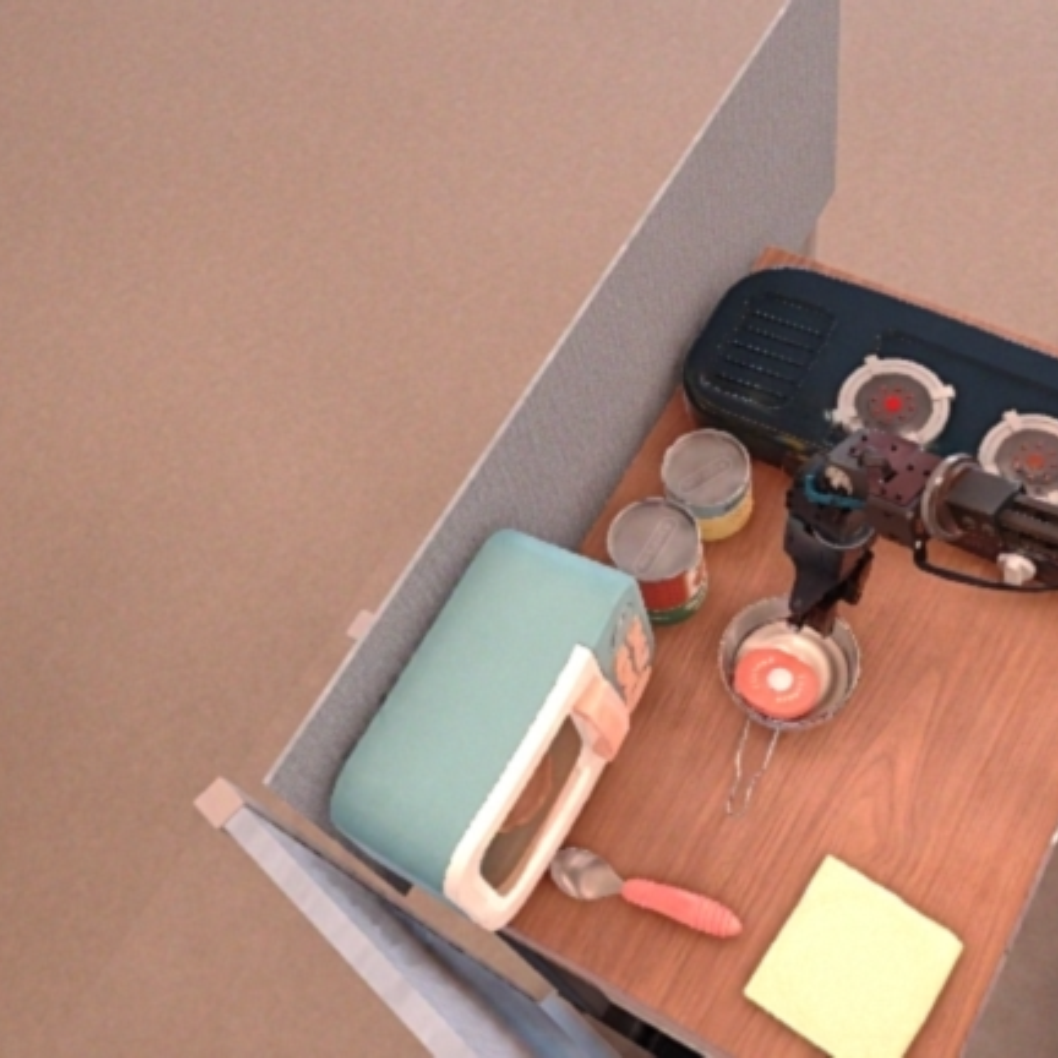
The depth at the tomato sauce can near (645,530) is 95.5 centimeters.
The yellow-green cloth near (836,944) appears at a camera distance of 87.4 centimeters.
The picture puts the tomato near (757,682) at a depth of 93.6 centimeters.
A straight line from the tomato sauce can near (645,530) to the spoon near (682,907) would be 25.9 centimeters long.
